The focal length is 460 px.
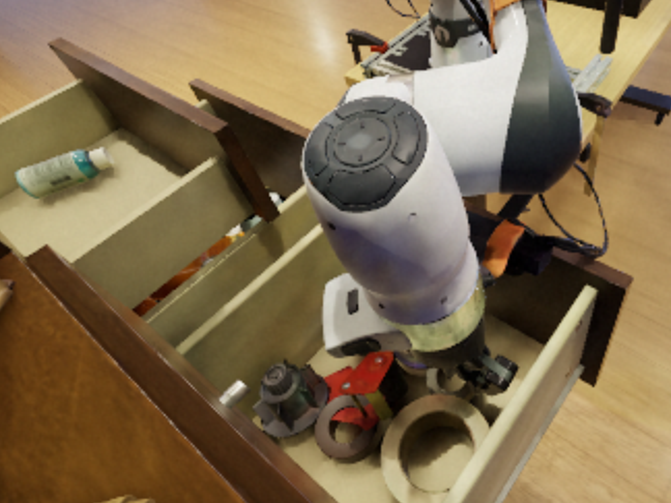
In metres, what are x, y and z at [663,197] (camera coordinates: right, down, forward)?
(1.218, -0.203, 1.455)

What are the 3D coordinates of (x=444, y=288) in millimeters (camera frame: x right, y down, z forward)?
(73, 24, 293)

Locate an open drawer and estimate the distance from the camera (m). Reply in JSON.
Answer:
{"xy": [276, 479], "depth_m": 0.239}

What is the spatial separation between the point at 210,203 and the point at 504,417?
0.346 m

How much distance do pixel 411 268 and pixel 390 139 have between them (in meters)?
0.073

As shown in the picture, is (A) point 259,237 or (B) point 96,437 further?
(A) point 259,237

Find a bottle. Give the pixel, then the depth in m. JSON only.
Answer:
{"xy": [38, 179], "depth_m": 0.634}

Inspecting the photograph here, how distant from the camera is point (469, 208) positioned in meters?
0.467

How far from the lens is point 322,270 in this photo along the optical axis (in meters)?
0.569

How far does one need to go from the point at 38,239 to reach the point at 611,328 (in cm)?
62.0

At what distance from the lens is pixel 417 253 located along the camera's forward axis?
254mm

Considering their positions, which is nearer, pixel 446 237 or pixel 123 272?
pixel 446 237

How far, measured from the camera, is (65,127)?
68.7cm

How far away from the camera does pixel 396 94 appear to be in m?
0.290

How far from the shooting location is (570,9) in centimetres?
111.4

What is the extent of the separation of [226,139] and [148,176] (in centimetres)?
20.9

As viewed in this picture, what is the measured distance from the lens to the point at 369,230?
0.241 metres

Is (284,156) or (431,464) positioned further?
(284,156)

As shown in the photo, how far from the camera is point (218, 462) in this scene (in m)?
0.255
